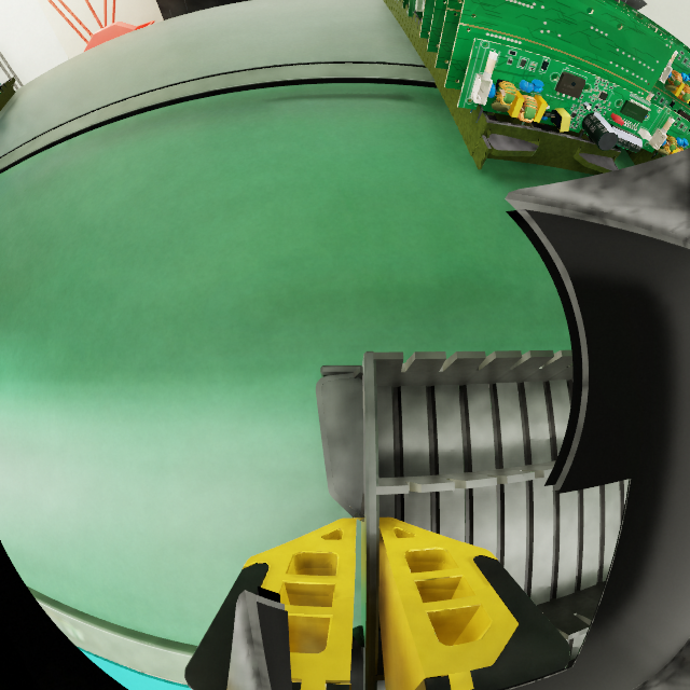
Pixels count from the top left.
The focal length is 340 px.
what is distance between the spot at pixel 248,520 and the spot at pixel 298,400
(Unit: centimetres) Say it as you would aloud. seven centimetres
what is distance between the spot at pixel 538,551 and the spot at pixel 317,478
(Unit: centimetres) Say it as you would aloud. eleven centimetres
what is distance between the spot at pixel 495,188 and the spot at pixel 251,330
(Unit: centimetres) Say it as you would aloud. nineteen centimetres
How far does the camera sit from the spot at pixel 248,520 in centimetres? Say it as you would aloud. fifteen centimetres
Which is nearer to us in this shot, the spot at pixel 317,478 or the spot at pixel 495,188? the spot at pixel 317,478
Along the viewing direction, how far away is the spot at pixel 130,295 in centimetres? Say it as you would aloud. eighteen centimetres
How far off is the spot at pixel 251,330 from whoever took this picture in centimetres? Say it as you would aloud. eighteen centimetres
